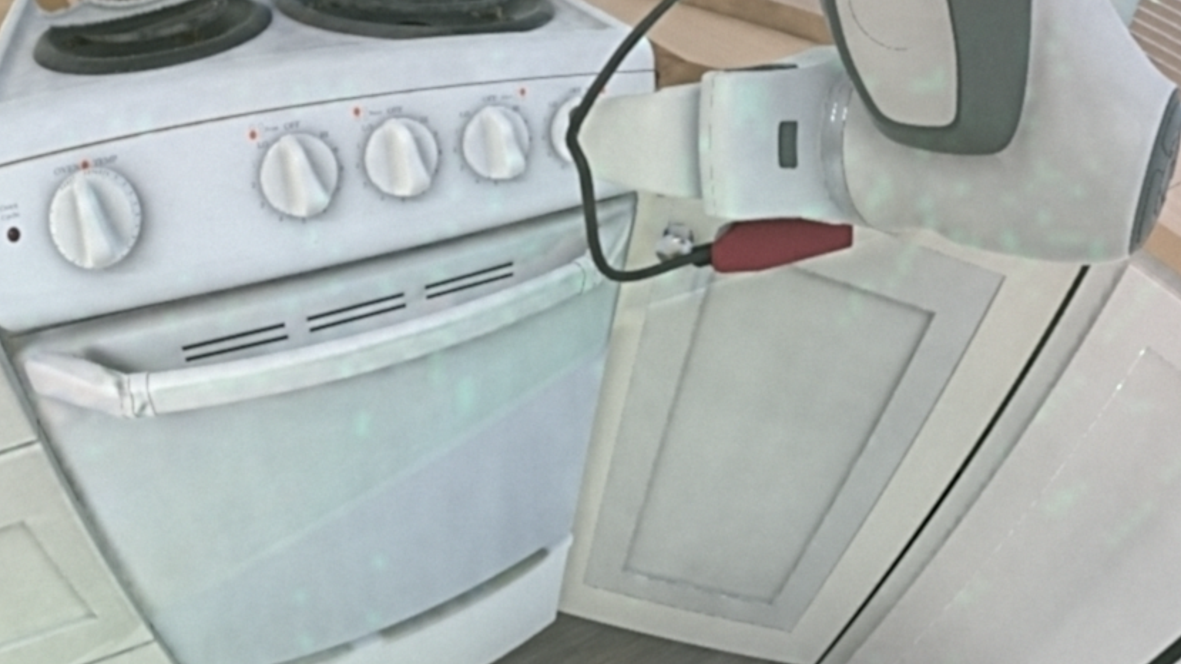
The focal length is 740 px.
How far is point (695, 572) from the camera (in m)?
1.013
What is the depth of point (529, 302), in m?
0.514
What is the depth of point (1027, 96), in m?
0.231
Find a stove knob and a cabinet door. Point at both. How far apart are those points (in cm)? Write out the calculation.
Stove knob: at (288, 185), depth ≈ 39.7 cm
Cabinet door: at (735, 393), depth ≈ 81.6 cm
Gap in the image plane ≈ 33.8 cm
Depth gap = 81.6 − 39.7 = 41.9 cm
Distance = √(gap in the image plane² + depth gap²) = √(33.8² + 41.9²) = 53.8 cm
